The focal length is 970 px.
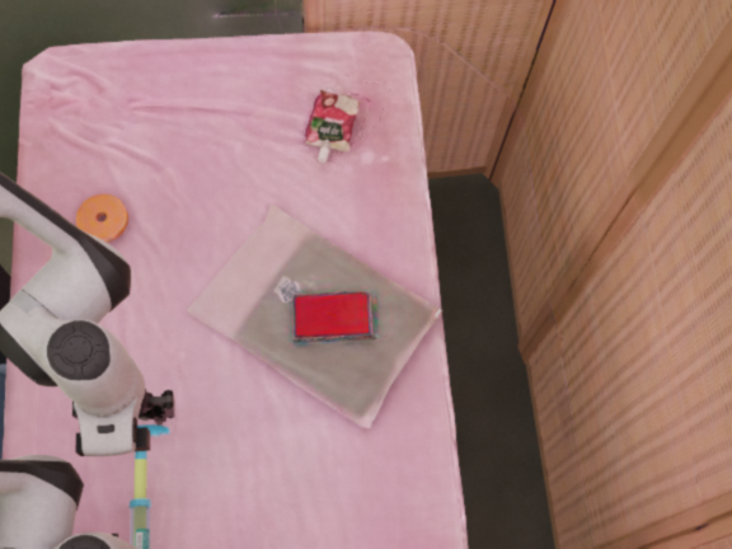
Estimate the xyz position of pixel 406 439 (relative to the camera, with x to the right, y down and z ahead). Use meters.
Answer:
(0.063, 0.261, 1.531)

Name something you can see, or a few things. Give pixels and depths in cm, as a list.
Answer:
- long toy (140, 512): 138.7 cm
- orange disc (109, 209): 164.5 cm

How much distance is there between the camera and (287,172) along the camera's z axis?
1.698m

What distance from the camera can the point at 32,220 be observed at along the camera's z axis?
110.1 cm

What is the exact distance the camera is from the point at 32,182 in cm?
167.5

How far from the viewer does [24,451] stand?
4.931ft

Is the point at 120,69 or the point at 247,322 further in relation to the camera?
the point at 120,69

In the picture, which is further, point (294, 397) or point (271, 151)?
point (271, 151)

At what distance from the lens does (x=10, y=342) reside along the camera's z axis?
1.123 metres

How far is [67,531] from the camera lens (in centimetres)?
112.6

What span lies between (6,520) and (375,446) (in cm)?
60.5

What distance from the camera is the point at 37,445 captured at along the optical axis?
59.34 inches

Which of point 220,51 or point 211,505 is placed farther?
point 220,51

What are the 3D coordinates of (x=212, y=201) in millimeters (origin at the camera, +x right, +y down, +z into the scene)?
(-266, -127, 1673)

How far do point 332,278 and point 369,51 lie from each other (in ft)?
1.527

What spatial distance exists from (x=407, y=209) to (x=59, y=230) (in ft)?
2.315

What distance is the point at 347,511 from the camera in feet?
4.877
